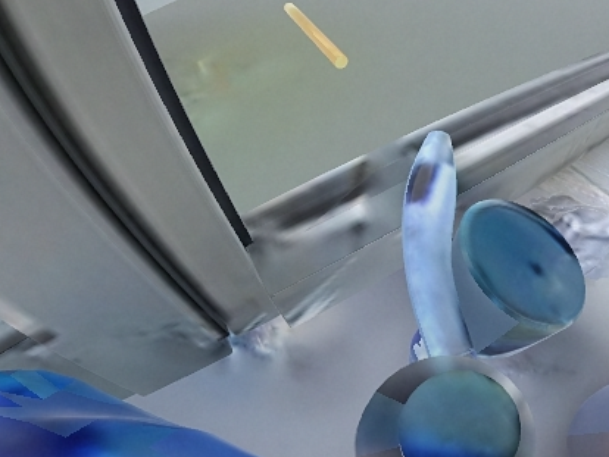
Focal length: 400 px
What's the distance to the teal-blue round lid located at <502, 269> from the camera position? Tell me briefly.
Maybe 7.7 in.
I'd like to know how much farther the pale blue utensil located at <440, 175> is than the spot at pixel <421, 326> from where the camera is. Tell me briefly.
1.5 in, approximately.
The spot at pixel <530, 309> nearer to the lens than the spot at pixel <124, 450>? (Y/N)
N
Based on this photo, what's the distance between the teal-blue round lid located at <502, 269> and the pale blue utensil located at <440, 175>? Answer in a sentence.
It's about 2.8 in.
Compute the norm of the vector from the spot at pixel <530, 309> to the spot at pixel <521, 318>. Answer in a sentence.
That's roughly 0.4 in.
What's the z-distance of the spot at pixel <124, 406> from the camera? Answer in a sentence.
The depth is 7.4 in.
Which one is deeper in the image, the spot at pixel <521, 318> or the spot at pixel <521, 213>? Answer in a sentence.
My answer is the spot at pixel <521, 213>.
